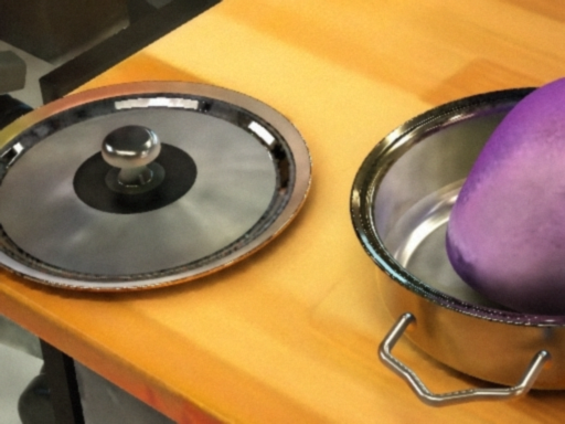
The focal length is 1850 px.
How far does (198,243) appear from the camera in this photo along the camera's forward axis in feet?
1.652

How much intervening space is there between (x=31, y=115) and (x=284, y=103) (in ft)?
0.250

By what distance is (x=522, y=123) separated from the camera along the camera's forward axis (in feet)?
1.456

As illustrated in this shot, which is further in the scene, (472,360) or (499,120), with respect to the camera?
(499,120)

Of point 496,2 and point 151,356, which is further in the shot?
point 496,2

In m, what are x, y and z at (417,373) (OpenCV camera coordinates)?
(0.034, 0.040, 0.459)

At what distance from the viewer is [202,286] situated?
19.40 inches

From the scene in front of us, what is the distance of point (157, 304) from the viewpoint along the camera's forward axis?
0.488m

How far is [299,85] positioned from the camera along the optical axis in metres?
0.568

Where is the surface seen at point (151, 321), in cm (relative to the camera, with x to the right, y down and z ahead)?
(-3.4, 2.9, 48.2)

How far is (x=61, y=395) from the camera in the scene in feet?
1.792

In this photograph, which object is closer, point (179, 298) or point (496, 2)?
point (179, 298)

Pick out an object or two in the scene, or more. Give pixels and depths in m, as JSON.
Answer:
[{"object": "metal pot lid", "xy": [104, 163], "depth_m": 0.532}]

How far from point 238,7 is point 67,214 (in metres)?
0.124

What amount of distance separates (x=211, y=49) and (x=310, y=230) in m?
0.102

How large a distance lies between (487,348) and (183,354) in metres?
0.080

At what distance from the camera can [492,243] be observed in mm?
447

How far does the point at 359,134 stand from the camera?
54.5 centimetres
